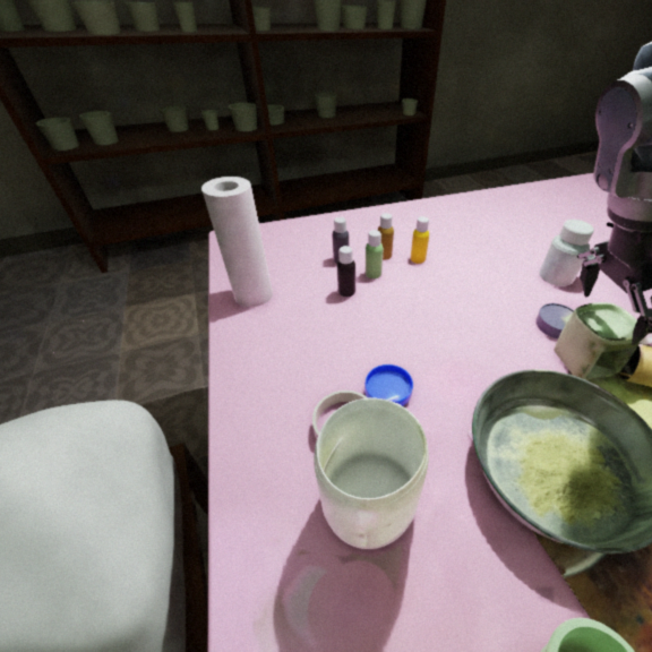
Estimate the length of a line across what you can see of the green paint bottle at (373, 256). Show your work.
Actual size ≈ 9.5 cm
Edge pixels: (373, 278), (375, 230)
Size in the image = sqrt((375 - 373)^2 + (278 - 230)^2) = 48 px
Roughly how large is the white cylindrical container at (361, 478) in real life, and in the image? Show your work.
Actual size ≈ 15.0 cm
Edge pixels: (349, 544), (385, 399)
Size in the image = sqrt((385 - 349)^2 + (544 - 399)^2) = 149 px
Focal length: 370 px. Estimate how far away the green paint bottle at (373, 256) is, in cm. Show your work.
Distance from the camera = focal length * actual size / size in the image = 370 * 9.5 / 48 = 73.2 cm
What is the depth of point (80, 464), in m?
0.455
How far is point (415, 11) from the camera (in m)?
1.807
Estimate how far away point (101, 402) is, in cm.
55.0
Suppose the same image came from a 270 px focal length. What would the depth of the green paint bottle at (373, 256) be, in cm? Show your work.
Distance from the camera = focal length * actual size / size in the image = 270 * 9.5 / 48 = 53.4 cm
